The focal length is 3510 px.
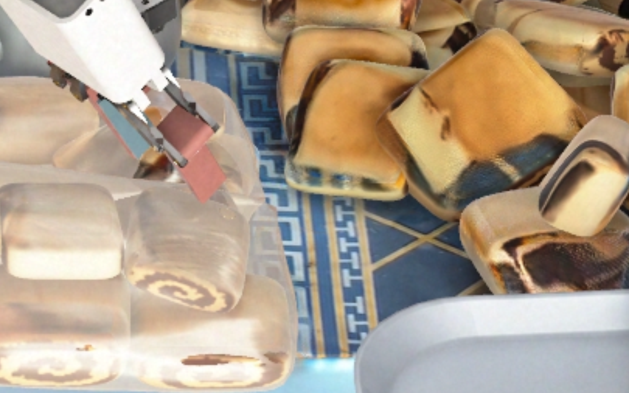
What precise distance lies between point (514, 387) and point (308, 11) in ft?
1.629

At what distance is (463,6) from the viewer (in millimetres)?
2625

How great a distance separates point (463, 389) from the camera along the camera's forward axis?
218.4cm

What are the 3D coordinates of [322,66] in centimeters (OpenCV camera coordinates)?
(0.6, -9.4, 252.0)

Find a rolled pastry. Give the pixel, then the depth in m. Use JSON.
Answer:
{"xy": [595, 179], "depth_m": 2.346}

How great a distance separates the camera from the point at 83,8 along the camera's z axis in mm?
1854

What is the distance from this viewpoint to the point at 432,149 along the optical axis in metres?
2.461

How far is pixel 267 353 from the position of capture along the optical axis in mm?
2245

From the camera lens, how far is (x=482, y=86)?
247.8cm

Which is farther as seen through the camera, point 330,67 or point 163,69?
point 330,67

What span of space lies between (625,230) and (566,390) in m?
0.215

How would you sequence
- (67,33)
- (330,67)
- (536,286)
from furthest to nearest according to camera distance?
(330,67) > (536,286) > (67,33)

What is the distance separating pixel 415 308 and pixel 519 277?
5.61 inches

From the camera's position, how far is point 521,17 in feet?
8.375

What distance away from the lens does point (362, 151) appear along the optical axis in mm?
2477

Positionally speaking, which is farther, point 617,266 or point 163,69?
point 617,266

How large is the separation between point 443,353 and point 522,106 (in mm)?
310

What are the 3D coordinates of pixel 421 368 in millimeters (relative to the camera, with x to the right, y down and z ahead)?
(67, 108, 2198)
